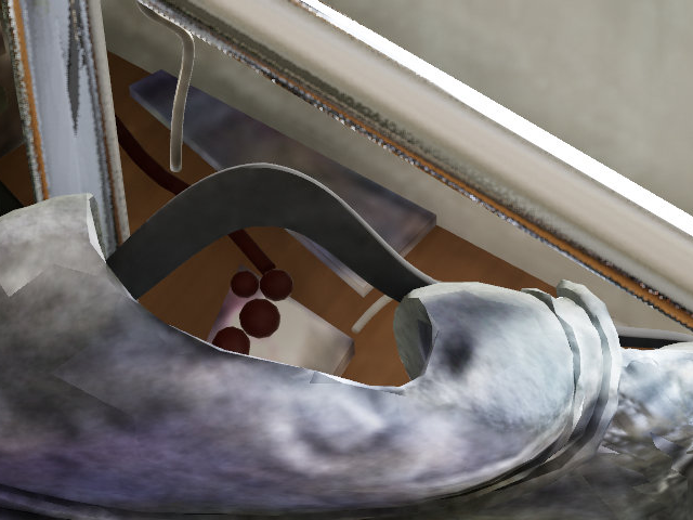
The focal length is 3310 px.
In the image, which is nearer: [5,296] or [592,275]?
[5,296]

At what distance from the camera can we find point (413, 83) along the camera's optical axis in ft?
2.51

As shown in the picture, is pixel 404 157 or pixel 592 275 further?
pixel 592 275

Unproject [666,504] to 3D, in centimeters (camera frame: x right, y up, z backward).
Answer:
(9.3, -7.1, -96.0)

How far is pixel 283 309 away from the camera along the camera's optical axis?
270.0 centimetres

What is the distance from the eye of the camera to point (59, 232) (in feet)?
2.72

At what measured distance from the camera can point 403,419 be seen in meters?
0.85

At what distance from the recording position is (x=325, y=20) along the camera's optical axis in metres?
0.78

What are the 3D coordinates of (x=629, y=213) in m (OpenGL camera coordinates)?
(0.063, 0.010, -0.742)

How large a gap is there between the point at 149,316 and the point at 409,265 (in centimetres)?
9.9

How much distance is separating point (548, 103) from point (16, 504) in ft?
5.55

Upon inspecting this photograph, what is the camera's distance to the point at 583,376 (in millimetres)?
883

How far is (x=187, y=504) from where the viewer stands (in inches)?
34.70

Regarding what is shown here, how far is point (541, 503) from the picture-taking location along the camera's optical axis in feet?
3.09

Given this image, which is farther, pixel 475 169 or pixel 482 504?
pixel 482 504

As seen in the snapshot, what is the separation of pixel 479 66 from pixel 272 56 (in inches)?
70.67

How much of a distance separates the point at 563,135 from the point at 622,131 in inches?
2.69

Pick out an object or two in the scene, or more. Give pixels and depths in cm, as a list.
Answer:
- clothes rack (303, 49): 77.4 cm
- dark hanger (244, 204): 86.9 cm
